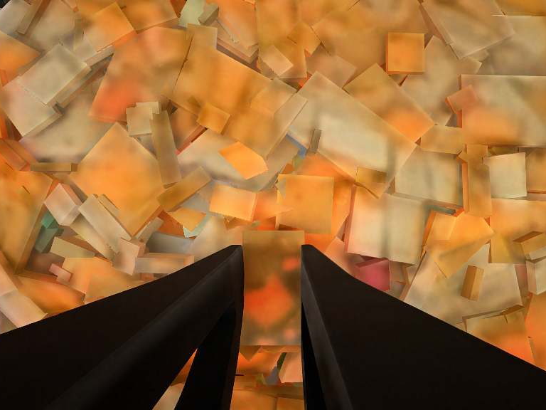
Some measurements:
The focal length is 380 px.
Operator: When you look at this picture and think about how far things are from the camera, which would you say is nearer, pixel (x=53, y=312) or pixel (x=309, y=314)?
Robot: pixel (x=309, y=314)
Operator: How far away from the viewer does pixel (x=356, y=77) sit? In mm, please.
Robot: 125
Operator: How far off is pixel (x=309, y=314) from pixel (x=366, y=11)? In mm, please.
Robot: 108
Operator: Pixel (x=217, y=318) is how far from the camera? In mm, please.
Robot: 69
